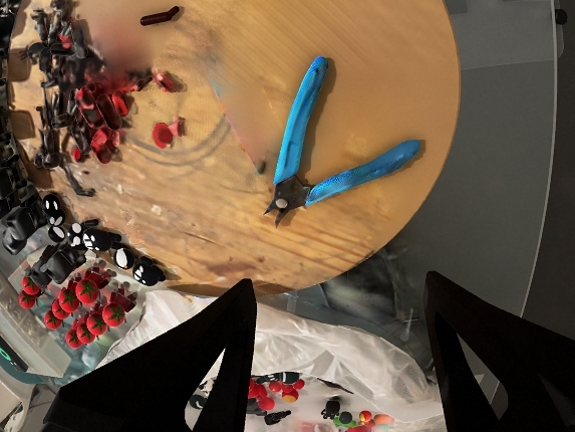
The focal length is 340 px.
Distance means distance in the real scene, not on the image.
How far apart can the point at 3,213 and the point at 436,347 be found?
0.39 m

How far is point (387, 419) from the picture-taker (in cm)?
43.1

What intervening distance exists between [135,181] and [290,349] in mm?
222

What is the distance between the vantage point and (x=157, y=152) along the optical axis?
248 mm

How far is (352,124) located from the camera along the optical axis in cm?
21.9

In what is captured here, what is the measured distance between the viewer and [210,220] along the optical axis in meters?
0.27

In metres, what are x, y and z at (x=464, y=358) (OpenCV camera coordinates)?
(0.053, 0.045, 0.088)

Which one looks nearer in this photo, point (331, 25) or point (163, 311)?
point (331, 25)

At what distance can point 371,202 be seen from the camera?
0.813 ft

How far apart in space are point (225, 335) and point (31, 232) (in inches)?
12.24

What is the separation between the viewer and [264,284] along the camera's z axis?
30.3cm

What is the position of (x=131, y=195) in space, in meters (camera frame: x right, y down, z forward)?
(-0.135, -0.016, 0.272)

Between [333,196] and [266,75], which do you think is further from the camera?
[333,196]

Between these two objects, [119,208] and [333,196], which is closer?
[333,196]

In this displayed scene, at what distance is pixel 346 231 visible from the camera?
0.26 metres

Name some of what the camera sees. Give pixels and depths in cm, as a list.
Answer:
- small dark figurine [57, 5]: 18.3 cm
- blue pliers [289, 156]: 22.8 cm

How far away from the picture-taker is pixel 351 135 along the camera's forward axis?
223 millimetres

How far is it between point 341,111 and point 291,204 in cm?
7.7
